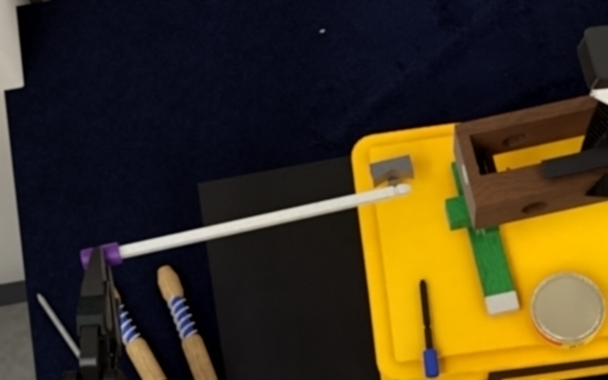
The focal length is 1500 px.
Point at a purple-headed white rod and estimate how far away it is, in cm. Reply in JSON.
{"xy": [112, 249], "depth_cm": 146.2}
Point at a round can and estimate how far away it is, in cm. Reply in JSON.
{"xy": [560, 316], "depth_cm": 152.4}
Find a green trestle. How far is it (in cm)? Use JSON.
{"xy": [498, 299], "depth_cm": 154.9}
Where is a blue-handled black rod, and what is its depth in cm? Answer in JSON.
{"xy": [430, 357], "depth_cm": 153.1}
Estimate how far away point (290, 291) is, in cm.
170.7
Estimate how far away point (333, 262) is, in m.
1.715
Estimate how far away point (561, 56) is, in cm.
179.1
